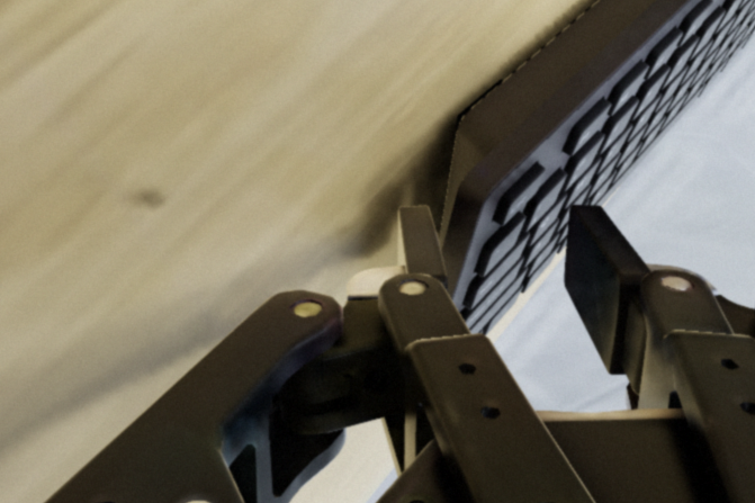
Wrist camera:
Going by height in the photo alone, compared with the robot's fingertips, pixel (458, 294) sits lower.
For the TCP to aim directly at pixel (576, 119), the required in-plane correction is 1.9 cm right and 2.8 cm up.
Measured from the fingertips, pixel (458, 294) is 2.2 cm away.
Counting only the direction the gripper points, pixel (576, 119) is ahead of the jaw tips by 0.7 cm.
